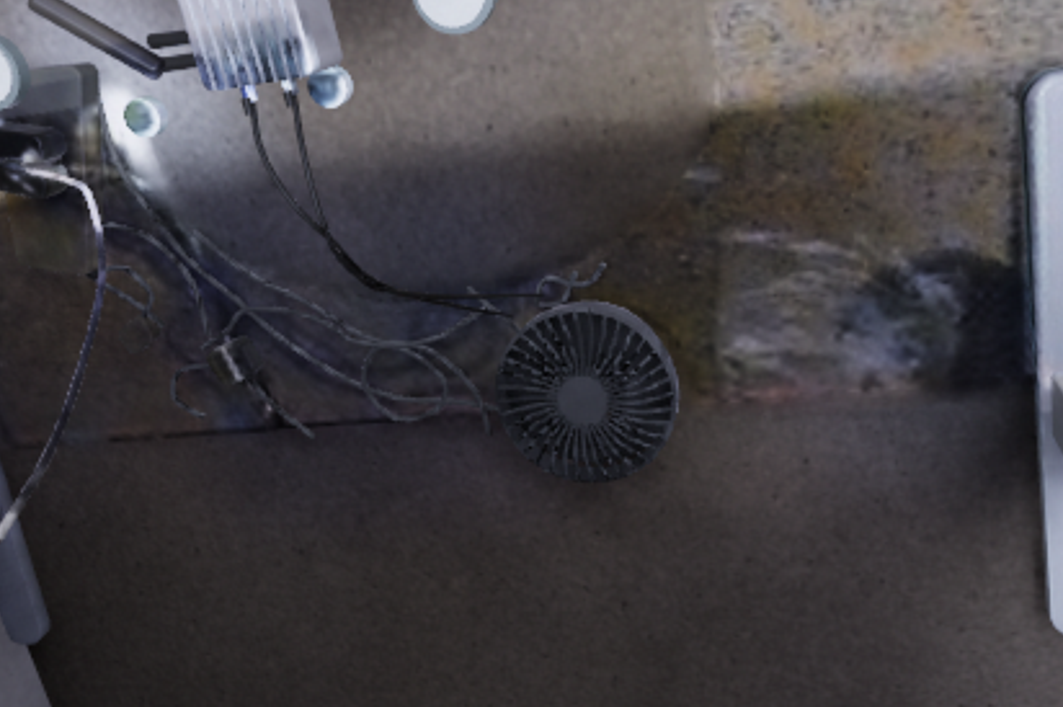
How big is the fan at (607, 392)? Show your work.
True size ≈ 21.1 cm
Opposite edges: (495, 392), (678, 392)
Apparent size = 678 - 495 = 183 px
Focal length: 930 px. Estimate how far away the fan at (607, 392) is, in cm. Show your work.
Distance = focal length * true size / apparent size = 930 * 21.1 / 183 = 107.2 cm
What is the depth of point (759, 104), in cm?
98.2
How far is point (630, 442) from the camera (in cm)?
107.9
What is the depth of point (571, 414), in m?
1.04
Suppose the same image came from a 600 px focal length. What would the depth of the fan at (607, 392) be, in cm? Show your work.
Distance = focal length * true size / apparent size = 600 * 21.1 / 183 = 69.2 cm
